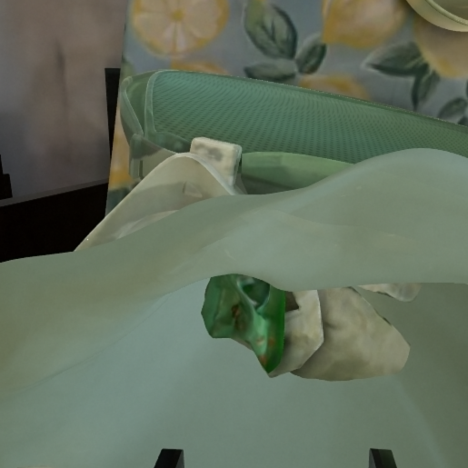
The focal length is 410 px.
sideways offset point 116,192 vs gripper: 151 mm left
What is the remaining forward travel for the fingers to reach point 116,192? ~231 mm
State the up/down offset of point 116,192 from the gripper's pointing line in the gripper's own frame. 72 mm up
